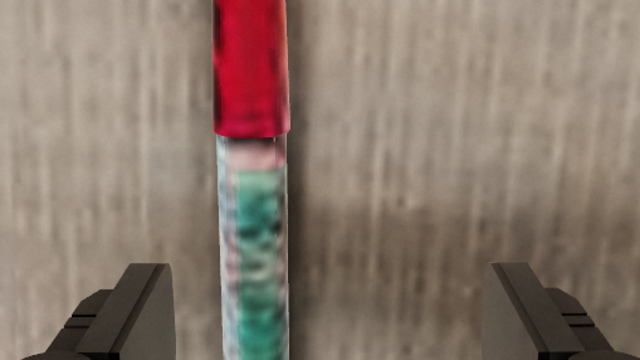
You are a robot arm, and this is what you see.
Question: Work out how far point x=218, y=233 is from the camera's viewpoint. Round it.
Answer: I'd say 8 inches.

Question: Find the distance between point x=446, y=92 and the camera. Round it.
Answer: Its depth is about 8 inches.

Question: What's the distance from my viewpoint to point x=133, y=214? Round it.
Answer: I'd say 8 inches.

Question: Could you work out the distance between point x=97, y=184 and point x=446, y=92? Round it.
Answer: My estimate is 3 inches.

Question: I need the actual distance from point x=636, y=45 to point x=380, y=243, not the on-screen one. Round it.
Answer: Estimated: 3 inches.

